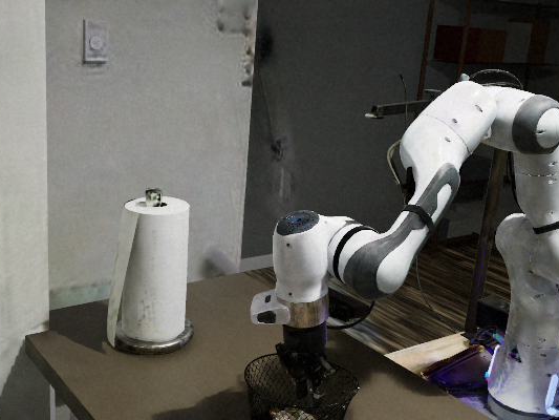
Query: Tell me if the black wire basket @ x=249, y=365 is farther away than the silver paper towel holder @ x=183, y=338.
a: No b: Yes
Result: a
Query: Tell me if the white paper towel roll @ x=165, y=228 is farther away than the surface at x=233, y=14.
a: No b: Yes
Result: a
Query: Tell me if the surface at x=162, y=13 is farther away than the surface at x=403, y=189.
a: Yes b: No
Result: a
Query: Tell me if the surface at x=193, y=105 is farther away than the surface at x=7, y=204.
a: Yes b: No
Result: a
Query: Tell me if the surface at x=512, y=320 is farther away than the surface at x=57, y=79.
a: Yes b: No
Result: b
